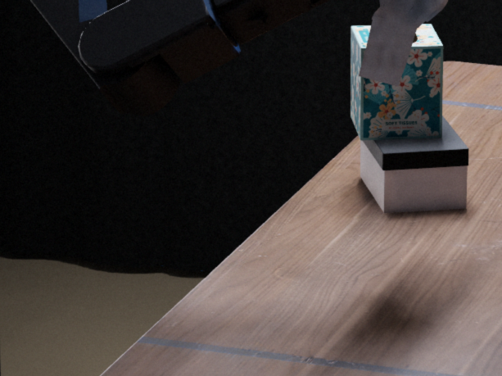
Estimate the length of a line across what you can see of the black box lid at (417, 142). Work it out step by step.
Physical size ≈ 13.4 cm
Edges: (366, 146), (462, 140)
Size in pixels = sqrt((462 - 366)^2 + (146 - 140)^2) = 96 px
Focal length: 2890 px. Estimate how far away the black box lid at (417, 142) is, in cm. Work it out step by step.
Distance = focal length * physical size / size in pixels = 2890 * 13.4 / 96 = 403.4 cm
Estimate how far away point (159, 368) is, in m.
3.334
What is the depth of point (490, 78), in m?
4.459
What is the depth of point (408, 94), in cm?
386.1
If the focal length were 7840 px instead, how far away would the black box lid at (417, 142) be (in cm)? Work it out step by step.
Distance = focal length * physical size / size in pixels = 7840 * 13.4 / 96 = 1094.3 cm
